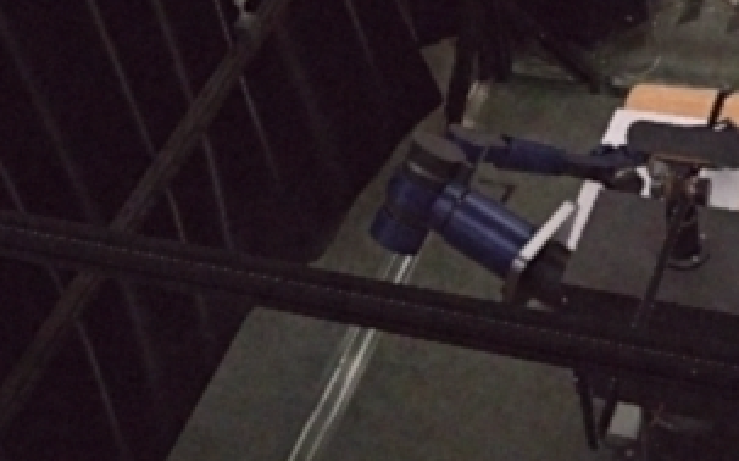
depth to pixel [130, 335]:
3.17 meters
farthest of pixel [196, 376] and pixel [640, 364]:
pixel [196, 376]
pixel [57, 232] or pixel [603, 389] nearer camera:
pixel [57, 232]
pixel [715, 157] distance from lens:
1.95 meters
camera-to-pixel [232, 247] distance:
3.65 meters
